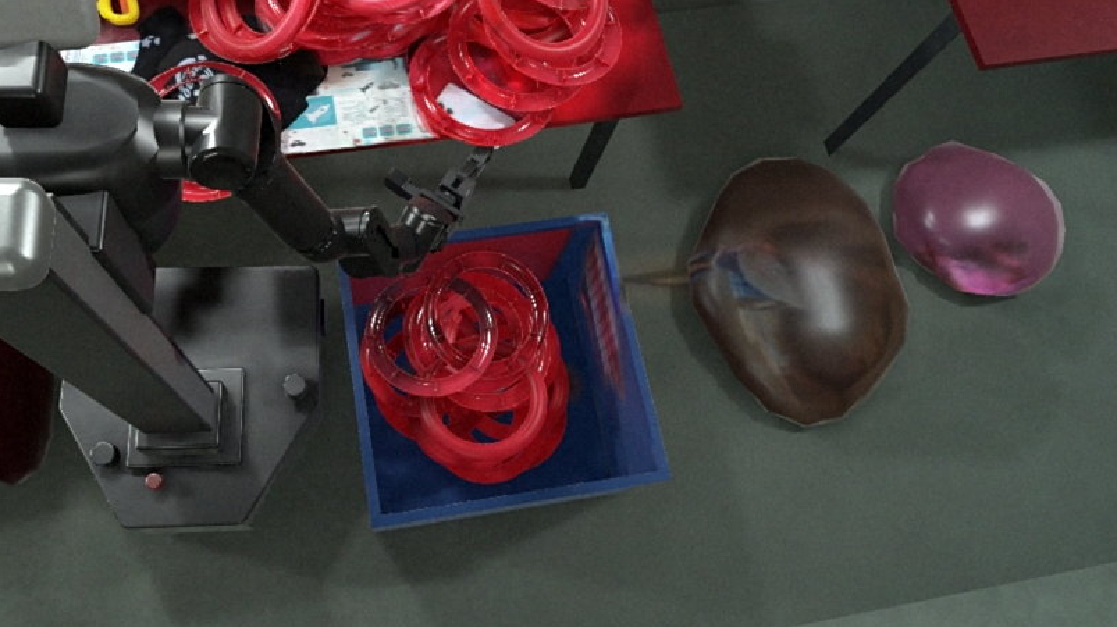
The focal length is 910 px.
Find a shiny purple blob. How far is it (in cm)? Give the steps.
Position in the image: (991, 237)
Edges: (946, 282), (1007, 160)
Size in the image = sqrt((1007 - 946)**2 + (282 - 160)**2) = 136 px
Actual size ~ 40.5 cm
Distance from the camera = focal length * actual size / size in the image = 910 * 40.5 / 136 = 271.0 cm
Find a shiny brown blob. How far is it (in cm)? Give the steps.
Position in the image: (764, 262)
Edges: (733, 173), (864, 402)
Size in the image = sqrt((864 - 733)**2 + (402 - 173)**2) = 264 px
Actual size ~ 71.4 cm
Distance from the camera = focal length * actual size / size in the image = 910 * 71.4 / 264 = 246.1 cm
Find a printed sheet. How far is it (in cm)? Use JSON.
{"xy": [355, 110], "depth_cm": 186.9}
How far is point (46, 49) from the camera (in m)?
1.086
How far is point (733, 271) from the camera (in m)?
2.468
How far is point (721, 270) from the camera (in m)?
2.478
